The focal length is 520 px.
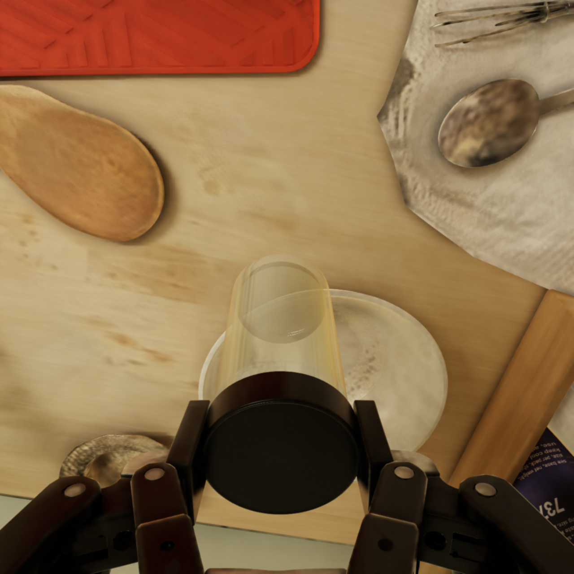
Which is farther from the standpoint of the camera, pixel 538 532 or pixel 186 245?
pixel 186 245

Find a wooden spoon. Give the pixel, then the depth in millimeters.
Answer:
(121, 201), 293 millimeters

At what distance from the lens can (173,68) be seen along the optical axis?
0.26 m

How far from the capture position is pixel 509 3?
0.822 ft

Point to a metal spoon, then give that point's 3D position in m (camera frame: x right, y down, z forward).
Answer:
(500, 120), at (0.113, -0.088, 0.274)

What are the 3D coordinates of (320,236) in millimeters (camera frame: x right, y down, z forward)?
(20, -30, 310)

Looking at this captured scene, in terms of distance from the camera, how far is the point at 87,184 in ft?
0.95

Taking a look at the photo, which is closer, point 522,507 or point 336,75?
point 522,507

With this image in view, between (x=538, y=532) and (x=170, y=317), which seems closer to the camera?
(x=538, y=532)

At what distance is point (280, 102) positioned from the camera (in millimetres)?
275

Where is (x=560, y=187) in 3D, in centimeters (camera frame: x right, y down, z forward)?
(15.6, -5.7, 29.5)

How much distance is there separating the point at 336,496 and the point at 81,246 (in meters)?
0.22

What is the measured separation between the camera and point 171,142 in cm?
28.4

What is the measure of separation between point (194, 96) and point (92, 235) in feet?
0.32

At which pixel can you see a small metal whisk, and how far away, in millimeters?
(545, 15), 245 millimeters

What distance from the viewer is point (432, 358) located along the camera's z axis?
29.3cm

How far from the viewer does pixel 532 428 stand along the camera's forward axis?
31.4 centimetres

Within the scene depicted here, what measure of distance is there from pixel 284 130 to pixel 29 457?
0.31m

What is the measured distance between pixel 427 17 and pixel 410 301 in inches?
6.40

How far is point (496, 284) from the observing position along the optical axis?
1.070 feet
